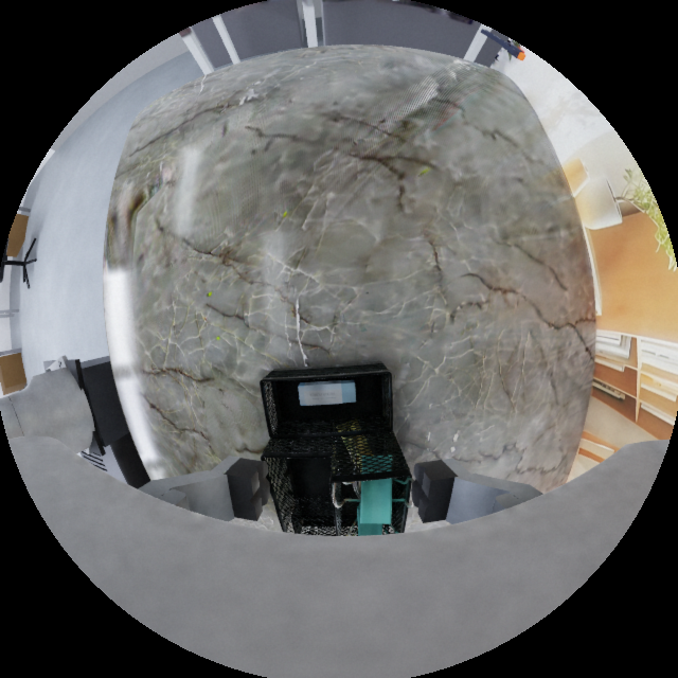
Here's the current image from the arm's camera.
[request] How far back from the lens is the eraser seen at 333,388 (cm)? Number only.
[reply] 20.4
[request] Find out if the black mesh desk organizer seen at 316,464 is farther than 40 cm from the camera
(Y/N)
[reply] N
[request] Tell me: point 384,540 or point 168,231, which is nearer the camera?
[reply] point 384,540
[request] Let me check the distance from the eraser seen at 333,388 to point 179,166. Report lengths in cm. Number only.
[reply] 31.6
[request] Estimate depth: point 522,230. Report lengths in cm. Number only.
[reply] 19.7
